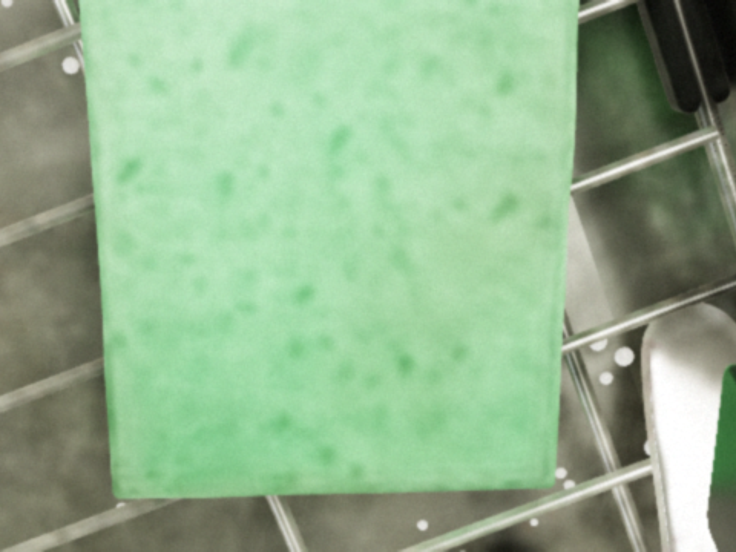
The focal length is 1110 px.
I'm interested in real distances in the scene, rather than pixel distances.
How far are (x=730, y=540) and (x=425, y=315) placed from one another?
0.074 m

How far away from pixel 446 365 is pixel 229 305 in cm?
3.7

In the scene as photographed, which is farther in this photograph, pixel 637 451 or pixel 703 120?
pixel 637 451

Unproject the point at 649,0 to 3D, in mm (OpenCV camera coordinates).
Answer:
(48, -47, 188)

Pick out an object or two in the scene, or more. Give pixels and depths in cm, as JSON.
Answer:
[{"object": "wire grid", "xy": [692, 51], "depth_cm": 18.9}]

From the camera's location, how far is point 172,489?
18.6 centimetres

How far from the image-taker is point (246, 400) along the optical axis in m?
0.183

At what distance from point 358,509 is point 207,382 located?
0.067 meters

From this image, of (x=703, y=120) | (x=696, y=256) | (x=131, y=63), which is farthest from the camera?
(x=696, y=256)

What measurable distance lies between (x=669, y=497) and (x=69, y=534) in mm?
108

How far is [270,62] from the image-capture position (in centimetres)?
17.1

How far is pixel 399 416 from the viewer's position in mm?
184

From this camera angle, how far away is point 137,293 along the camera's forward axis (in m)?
0.179

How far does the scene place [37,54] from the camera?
7.26 inches

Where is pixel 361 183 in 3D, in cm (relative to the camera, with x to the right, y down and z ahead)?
(-0.1, -1.5, 17.5)

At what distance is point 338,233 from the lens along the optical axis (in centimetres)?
17.7

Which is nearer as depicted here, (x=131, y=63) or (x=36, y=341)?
(x=131, y=63)

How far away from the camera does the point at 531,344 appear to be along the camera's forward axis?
0.181 metres
